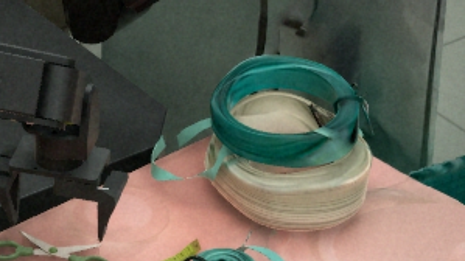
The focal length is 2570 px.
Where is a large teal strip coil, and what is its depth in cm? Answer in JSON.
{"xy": [241, 80], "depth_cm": 303.5}
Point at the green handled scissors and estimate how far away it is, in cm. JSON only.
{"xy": [44, 246], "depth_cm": 292.5}
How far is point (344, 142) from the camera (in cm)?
296.3
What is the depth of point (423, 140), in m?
3.342
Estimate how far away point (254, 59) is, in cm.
303.9
